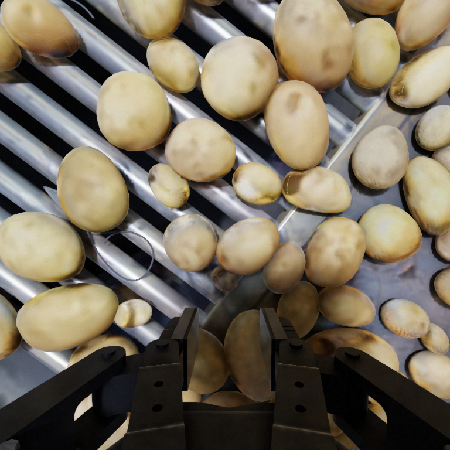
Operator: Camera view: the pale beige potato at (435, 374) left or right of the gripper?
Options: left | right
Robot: right
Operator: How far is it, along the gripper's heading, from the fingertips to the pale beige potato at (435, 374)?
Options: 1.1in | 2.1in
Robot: 2.1in
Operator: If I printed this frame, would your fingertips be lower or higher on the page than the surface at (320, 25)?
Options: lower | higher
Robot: lower
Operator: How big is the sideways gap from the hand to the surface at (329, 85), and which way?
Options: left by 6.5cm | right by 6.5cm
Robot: right by 6.5cm
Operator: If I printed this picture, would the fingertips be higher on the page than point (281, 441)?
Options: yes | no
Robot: yes
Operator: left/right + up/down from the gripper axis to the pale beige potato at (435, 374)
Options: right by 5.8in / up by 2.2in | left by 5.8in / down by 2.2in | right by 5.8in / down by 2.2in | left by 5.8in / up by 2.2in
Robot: right by 5.8in / down by 2.2in
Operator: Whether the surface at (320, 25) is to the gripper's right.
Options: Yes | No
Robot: Yes
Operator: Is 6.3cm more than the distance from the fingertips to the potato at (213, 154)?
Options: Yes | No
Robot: No
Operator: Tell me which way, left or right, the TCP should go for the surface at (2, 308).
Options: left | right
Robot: left
